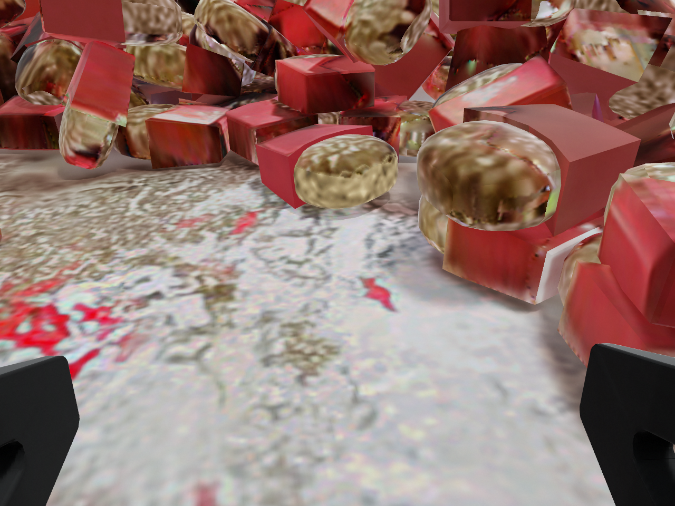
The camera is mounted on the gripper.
Find the distance between the ornament @ (x=478, y=154) and the camera.
0.217 m
Find the distance between the spot at pixel (x=348, y=83) and the camera.
0.379 m
Find the distance between the spot at pixel (x=564, y=271) and the camera.
0.217 m
Find the distance between the spot at pixel (x=534, y=5) and the camera.
0.327 m
